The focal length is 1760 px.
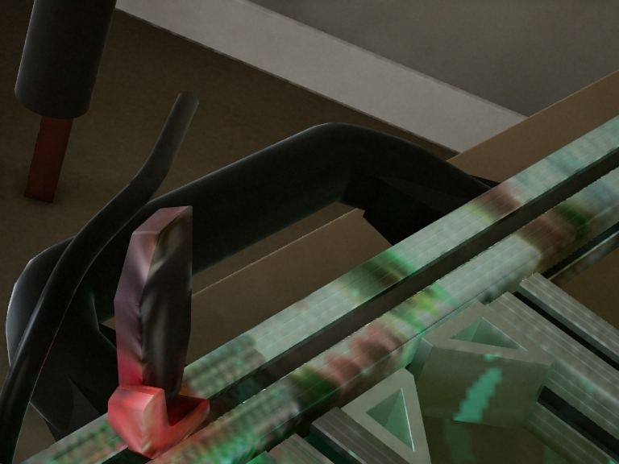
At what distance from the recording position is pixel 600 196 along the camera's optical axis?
2.386ft

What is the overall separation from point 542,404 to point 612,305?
0.105m

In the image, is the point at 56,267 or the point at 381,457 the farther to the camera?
the point at 381,457

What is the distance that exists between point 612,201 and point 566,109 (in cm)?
13.9

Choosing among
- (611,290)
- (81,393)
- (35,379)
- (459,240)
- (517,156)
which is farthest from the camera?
(517,156)

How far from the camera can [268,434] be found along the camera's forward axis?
0.557 m

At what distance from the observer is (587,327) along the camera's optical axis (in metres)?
0.652

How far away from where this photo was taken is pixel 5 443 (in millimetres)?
519

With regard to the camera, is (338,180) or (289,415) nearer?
(289,415)

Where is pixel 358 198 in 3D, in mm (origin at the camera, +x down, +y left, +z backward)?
(-14, -20, -716)

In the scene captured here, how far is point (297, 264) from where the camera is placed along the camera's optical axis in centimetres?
69.5

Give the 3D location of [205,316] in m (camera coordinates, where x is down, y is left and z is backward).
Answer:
(0.031, 0.039, -0.654)

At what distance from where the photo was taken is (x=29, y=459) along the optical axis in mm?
517

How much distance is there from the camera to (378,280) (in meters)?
0.636

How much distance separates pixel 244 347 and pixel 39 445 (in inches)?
2.94

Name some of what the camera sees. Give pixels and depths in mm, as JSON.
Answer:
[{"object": "black cord", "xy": [96, 234], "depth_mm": 545}]

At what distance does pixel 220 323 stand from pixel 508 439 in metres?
0.115

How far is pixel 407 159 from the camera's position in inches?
28.04
